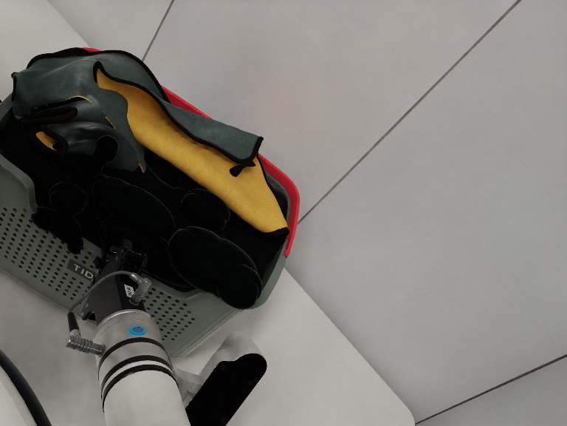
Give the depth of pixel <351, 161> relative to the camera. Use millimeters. 841 mm
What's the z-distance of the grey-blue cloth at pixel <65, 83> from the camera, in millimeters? 595 mm
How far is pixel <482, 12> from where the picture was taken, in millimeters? 667 mm
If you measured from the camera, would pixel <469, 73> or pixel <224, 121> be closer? Pixel <469, 73>
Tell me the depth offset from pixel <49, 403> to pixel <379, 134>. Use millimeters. 159 mm
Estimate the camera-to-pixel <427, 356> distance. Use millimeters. 910 mm
